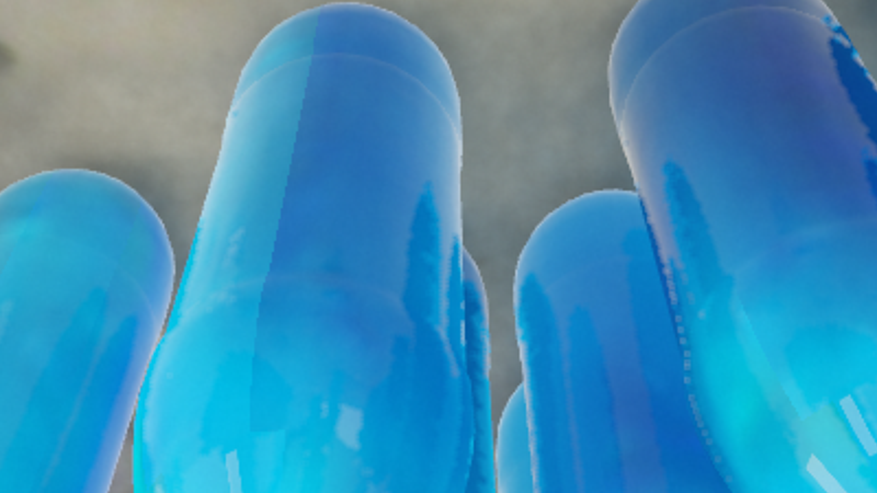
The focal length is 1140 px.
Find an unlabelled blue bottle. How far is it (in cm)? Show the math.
Pixel: (314, 296)
Opposite edges: (166, 330), (464, 353)
Size in the image = sqrt((464 - 166)^2 + (353 - 330)^2) = 299 px
Real size: about 6.6 cm
Distance = focal length * real size / size in the image = 1140 * 6.6 / 299 = 25.2 cm
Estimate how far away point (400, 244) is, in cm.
27.2
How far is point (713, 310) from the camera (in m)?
0.248
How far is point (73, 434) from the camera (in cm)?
32.6
